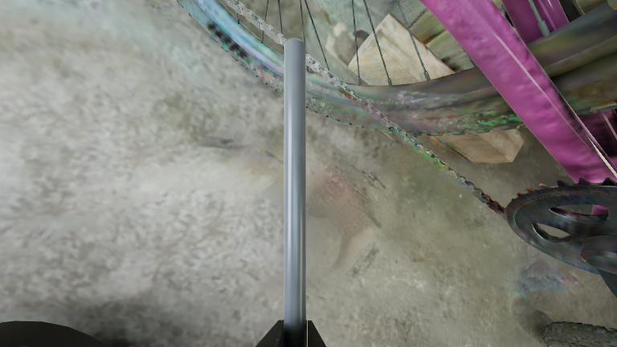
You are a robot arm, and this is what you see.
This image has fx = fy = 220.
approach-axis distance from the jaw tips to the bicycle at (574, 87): 3.0 inches
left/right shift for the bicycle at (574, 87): 7.2 inches right
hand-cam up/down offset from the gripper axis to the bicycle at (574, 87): 4.3 inches up
